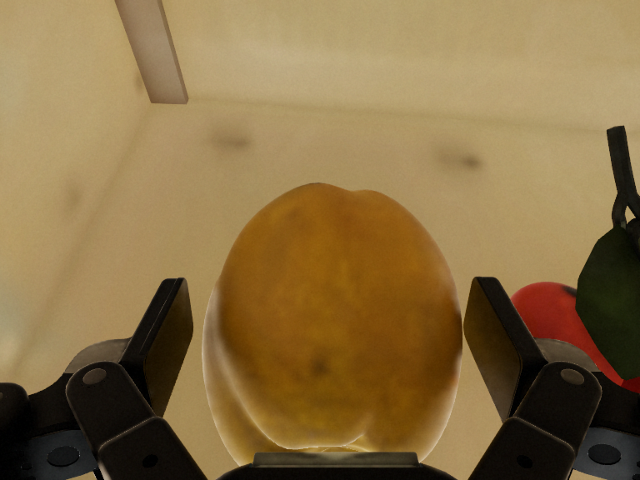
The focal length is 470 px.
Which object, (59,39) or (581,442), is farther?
(59,39)

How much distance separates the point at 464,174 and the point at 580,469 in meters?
0.159

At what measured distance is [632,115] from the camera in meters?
0.244

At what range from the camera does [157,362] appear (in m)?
0.115

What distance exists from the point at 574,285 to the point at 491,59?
0.114 m

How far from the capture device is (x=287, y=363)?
0.112m

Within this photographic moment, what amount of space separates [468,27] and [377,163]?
7.5 cm

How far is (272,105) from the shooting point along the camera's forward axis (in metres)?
0.266

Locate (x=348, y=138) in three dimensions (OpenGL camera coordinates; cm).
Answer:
(1.5, 5.4, -25.0)

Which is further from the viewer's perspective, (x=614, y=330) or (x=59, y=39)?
(x=59, y=39)

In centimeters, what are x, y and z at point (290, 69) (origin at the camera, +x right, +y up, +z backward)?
(-1.6, 9.0, -24.6)

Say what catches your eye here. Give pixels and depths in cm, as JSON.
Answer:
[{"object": "yellow bell pepper", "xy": [359, 355], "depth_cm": 10.9}]

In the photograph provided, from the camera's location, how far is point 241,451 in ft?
0.431

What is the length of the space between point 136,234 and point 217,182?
0.151 feet

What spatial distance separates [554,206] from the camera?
223 mm

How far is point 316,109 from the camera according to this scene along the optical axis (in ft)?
0.867

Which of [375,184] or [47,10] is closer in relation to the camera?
[47,10]

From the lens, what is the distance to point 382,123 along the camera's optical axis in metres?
0.257
